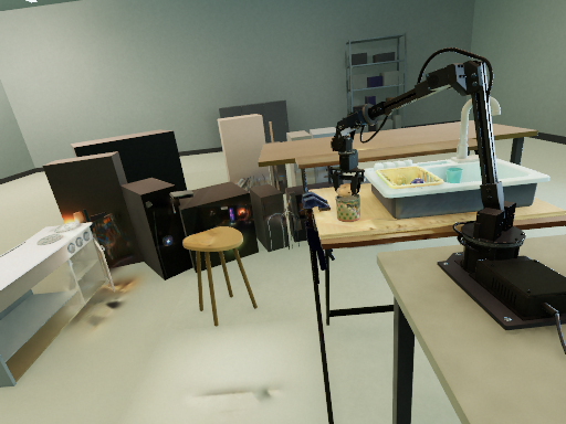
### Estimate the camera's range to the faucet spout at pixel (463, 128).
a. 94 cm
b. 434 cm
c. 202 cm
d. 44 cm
a. 94 cm

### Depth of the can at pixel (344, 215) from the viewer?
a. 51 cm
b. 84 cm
b. 84 cm

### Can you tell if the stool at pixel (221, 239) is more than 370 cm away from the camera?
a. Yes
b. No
b. No

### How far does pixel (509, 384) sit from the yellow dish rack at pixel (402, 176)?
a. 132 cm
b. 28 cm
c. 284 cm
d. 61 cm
d. 61 cm

